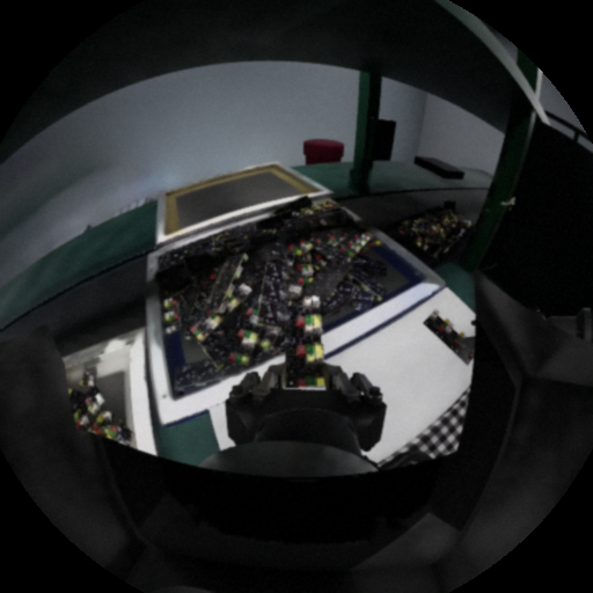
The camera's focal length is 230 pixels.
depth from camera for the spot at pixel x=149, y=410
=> Measured from the camera, the spot at pixel x=149, y=410 is 23.1 cm away.
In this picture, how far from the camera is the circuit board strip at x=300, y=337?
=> The circuit board strip at x=300, y=337 lies at roughly 24.4 cm from the camera.
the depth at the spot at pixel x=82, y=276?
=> The range from the camera to the spot at pixel x=82, y=276 is 44.0 cm.
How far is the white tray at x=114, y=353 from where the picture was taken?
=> The white tray at x=114, y=353 has a depth from the camera of 28.8 cm.
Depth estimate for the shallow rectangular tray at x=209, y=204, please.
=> The shallow rectangular tray at x=209, y=204 lies at roughly 63.9 cm from the camera.
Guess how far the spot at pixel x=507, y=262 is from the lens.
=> From where the picture was taken, the spot at pixel x=507, y=262 is about 35.8 cm away.
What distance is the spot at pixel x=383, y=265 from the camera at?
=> The depth of the spot at pixel x=383, y=265 is 42.1 cm.
